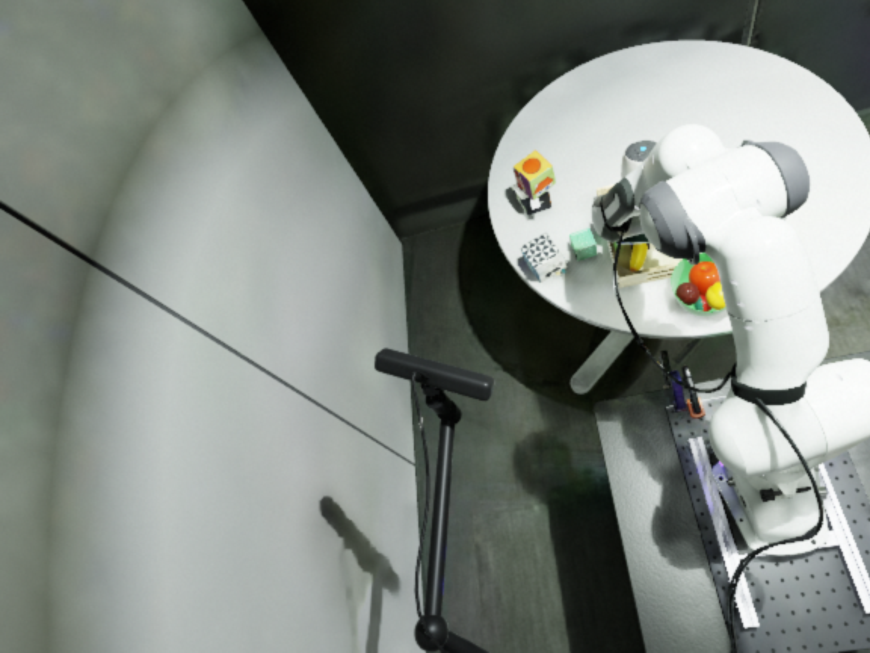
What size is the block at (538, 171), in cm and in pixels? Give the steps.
Real size: about 11.0 cm
Endpoints: (518, 187), (550, 163)
Size in pixels = sqrt((550 - 518)^2 + (187 - 163)^2) = 40 px
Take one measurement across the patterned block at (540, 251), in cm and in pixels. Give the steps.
Real size: about 10.4 cm
Endpoints: (534, 238), (552, 275)
Size in pixels = sqrt((552 - 534)^2 + (275 - 238)^2) = 41 px
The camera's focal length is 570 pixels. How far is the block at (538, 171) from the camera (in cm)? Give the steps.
Depth = focal length * real size / size in pixels = 570 * 11.0 / 40 = 156.8 cm
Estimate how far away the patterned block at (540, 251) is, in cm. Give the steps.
Depth = focal length * real size / size in pixels = 570 * 10.4 / 41 = 144.6 cm
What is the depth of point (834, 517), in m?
1.028
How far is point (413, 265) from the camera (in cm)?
254.0
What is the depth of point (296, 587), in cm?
119.5
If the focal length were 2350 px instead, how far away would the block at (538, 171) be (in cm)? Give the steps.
Depth = focal length * real size / size in pixels = 2350 * 11.0 / 40 = 646.2 cm
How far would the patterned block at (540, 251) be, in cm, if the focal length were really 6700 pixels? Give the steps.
Depth = focal length * real size / size in pixels = 6700 * 10.4 / 41 = 1699.5 cm
